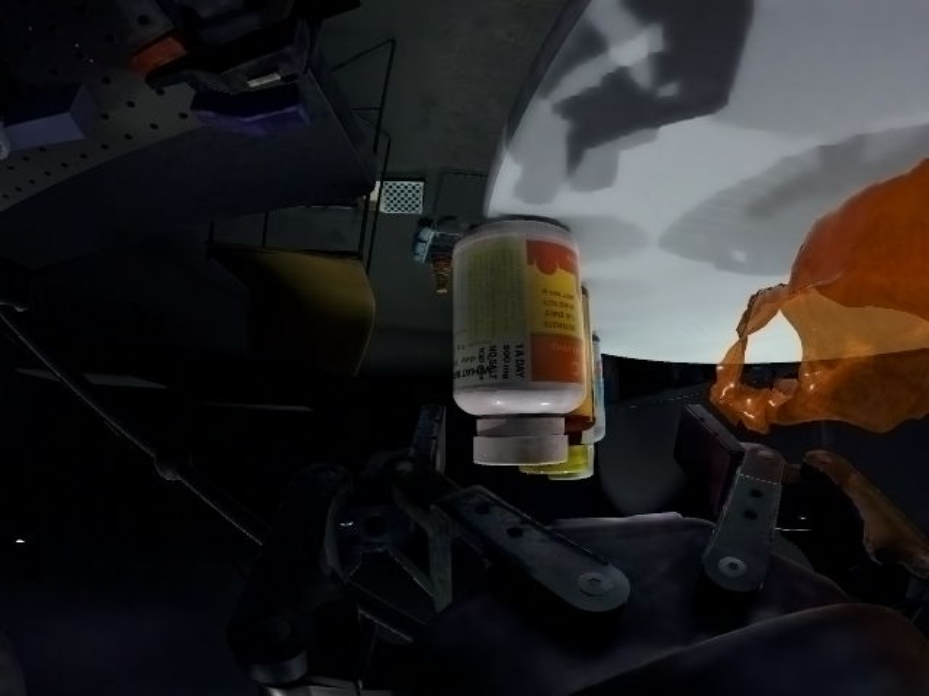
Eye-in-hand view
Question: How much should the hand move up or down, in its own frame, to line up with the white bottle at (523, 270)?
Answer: up by 5.1 cm

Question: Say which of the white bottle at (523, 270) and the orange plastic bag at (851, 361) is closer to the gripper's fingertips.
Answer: the white bottle

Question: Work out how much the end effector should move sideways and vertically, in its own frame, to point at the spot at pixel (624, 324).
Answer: right by 9.5 cm / down by 1.3 cm

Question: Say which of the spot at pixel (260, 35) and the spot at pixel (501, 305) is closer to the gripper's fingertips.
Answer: the spot at pixel (501, 305)

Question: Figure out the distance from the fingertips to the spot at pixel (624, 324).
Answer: 23.4 cm

